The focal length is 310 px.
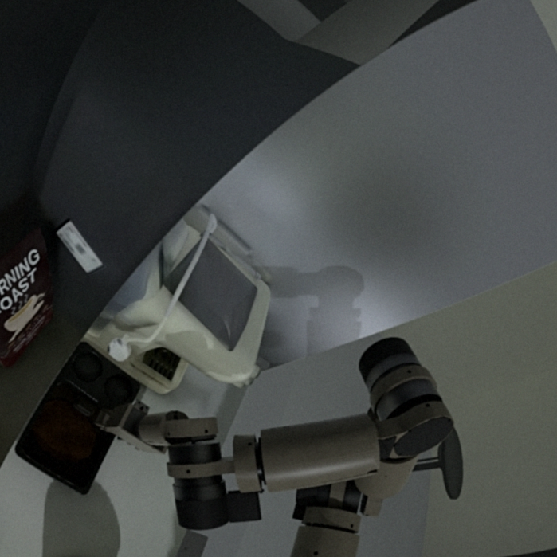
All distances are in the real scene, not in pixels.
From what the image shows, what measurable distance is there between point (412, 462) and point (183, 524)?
307 millimetres

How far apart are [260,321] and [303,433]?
0.853ft

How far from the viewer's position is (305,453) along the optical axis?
0.845 feet

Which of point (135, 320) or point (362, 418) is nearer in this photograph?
point (362, 418)

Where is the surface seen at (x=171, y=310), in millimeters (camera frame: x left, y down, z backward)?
(139, 40, -390)

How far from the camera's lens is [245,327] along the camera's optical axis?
0.482 m

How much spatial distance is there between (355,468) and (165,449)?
274mm

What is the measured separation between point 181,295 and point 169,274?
33 mm

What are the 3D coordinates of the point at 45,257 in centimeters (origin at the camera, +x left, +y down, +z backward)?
(27.3, -3.3, -29.9)

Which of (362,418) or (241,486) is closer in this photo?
(241,486)

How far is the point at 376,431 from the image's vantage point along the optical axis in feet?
0.906

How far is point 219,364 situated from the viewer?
0.438 meters

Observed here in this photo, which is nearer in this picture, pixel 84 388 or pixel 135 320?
pixel 135 320

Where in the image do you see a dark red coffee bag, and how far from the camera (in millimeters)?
(5, 326), 266 millimeters

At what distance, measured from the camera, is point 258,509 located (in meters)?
0.256

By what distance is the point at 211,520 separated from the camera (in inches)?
9.19

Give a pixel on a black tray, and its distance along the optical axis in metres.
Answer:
[92,374], 0.497 metres

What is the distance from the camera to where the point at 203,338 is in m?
0.417

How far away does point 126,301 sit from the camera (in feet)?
1.250
